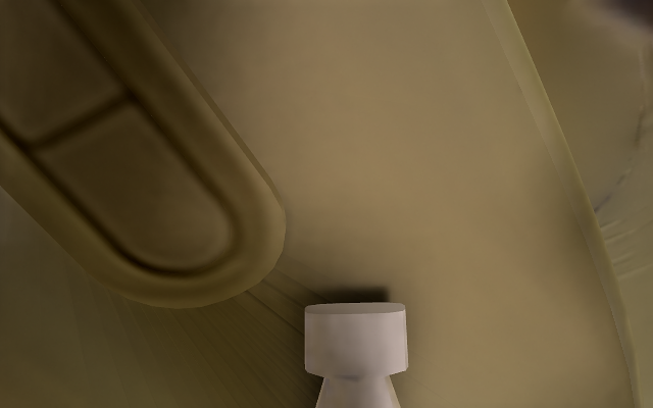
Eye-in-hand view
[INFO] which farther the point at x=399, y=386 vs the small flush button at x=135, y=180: The point at x=399, y=386.
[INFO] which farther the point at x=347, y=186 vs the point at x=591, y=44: The point at x=591, y=44.
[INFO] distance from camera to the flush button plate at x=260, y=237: 0.147 m.
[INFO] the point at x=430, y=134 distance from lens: 0.138 m.
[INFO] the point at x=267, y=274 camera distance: 0.157 m.
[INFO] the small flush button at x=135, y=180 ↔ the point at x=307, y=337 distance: 0.047 m.
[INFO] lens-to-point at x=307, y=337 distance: 0.153 m.
